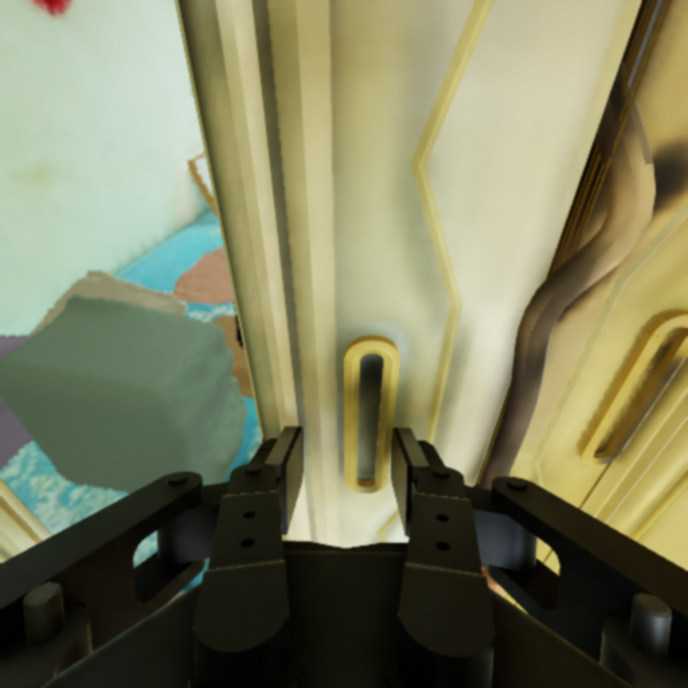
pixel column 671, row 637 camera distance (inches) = 2.5
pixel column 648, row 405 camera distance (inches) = 6.3
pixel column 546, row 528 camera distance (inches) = 3.3
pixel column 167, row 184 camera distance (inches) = 3.5
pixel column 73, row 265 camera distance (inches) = 4.1
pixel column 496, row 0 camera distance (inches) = 3.1
